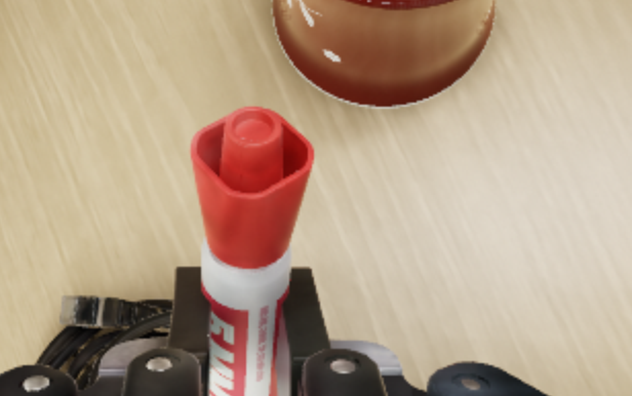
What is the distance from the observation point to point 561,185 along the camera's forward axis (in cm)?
34.6

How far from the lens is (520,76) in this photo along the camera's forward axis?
1.171ft

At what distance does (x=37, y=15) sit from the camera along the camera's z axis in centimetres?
36.7

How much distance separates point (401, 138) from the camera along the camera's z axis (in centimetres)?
35.1

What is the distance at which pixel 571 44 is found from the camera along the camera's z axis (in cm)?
36.0

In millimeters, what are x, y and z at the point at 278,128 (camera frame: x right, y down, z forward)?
(-6, -11, 129)

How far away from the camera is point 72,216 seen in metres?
0.345

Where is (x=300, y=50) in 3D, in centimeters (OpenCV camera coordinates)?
(-0.7, -6.0, 34.7)

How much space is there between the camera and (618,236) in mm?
341

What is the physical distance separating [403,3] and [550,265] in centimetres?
13.0

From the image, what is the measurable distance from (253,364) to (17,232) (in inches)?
8.22

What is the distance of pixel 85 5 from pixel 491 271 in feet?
0.677

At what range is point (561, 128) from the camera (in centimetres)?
35.2

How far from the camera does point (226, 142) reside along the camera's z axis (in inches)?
5.08

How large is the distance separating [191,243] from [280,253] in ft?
0.659

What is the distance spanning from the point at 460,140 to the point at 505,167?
0.067ft

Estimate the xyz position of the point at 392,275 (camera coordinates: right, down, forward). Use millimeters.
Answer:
(30, 31, 338)
